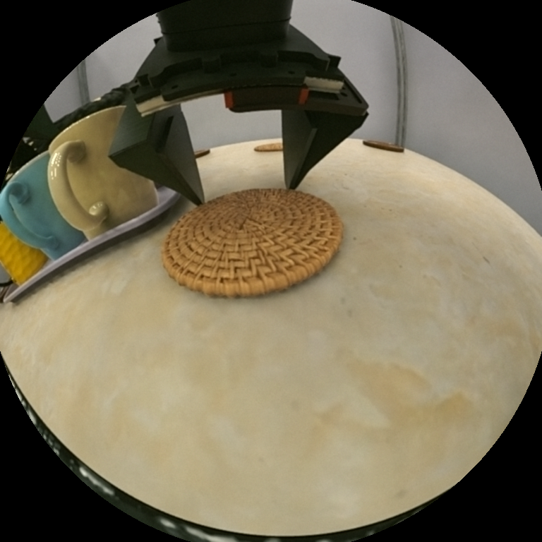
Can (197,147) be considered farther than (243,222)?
Yes

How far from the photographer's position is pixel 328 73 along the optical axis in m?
0.044

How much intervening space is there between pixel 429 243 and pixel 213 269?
0.111 metres

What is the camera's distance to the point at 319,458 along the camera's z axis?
0.030m

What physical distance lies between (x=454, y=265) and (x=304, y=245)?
3.17 inches

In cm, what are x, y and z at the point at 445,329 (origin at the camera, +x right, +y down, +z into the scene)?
(6.2, 2.1, 4.7)

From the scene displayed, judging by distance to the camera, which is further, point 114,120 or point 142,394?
point 114,120

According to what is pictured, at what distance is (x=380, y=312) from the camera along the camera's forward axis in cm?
5.8

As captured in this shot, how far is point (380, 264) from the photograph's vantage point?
74mm

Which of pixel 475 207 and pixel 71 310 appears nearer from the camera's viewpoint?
pixel 71 310

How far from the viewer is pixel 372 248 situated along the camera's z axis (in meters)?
0.083

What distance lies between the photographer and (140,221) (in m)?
0.105

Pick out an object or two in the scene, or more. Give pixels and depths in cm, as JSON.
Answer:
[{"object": "purple tray", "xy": [157, 212], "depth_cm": 11.2}, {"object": "light brown coaster", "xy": [256, 251], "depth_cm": 7.7}]

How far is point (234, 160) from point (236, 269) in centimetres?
27.3

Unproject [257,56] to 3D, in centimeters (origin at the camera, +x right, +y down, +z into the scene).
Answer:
(-0.5, -7.7, 3.9)

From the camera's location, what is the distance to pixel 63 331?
0.195 ft

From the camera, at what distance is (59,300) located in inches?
3.07
